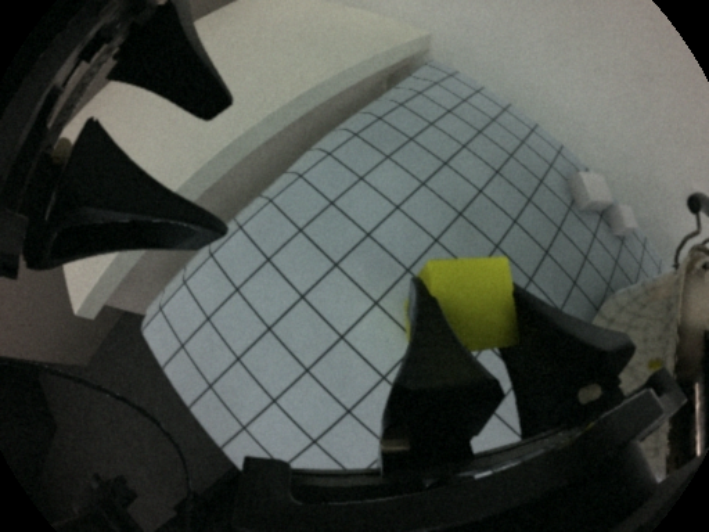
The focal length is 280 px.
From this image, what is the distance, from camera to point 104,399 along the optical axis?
2.770 ft

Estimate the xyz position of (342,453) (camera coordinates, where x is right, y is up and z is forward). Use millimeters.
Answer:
(-9, -149, 184)

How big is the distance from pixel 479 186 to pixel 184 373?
336mm

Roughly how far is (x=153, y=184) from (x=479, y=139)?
1.035 ft

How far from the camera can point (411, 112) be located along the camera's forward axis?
0.932 feet

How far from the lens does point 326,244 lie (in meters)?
0.236

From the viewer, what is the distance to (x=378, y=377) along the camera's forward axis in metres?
0.202

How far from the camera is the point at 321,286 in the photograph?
225 millimetres

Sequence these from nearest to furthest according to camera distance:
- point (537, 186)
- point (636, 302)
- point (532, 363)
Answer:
point (532, 363), point (636, 302), point (537, 186)

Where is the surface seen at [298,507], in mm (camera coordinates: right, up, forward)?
(-11, -48, 39)

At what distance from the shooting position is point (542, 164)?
0.859ft

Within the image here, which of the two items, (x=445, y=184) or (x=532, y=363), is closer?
(x=532, y=363)

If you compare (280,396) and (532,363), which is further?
(280,396)

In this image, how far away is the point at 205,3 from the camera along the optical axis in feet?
1.371

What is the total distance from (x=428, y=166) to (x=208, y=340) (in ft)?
0.873

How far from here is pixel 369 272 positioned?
22.8 centimetres

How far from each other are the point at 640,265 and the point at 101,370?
1.841 m
